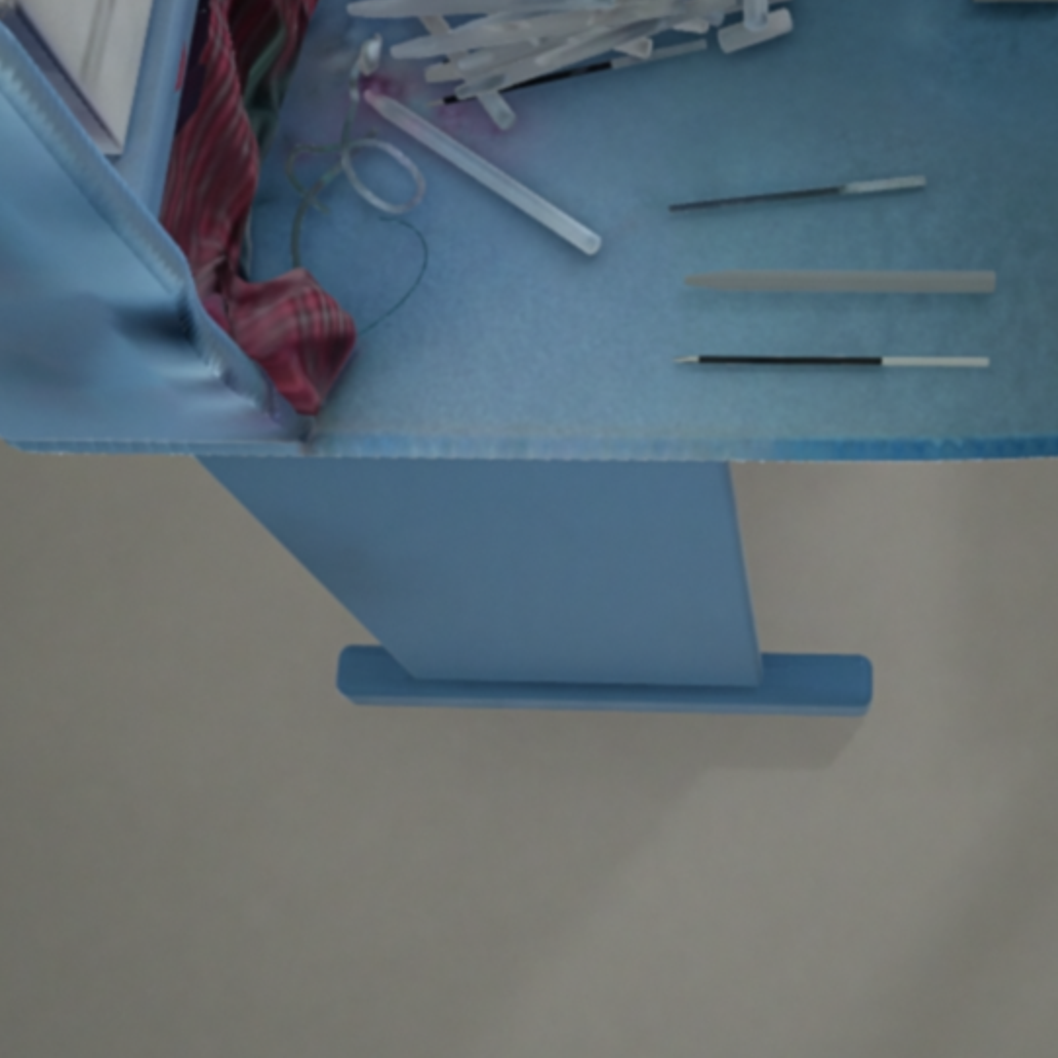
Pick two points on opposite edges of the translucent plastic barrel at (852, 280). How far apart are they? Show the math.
Physical size: about 12.8 cm
Endpoints: (685, 279), (995, 282)
Apparent size = sqrt((995 - 685)^2 + (282 - 279)^2) = 310 px
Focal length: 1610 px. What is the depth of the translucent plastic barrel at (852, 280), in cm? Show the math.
Distance from the camera = focal length * physical size / apparent size = 1610 * 12.8 / 310 = 66.5 cm
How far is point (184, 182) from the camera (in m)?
0.633
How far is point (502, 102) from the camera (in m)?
0.694
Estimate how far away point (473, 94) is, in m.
0.691
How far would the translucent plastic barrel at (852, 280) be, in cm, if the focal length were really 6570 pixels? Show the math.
Distance from the camera = focal length * physical size / apparent size = 6570 * 12.8 / 310 = 271.3 cm
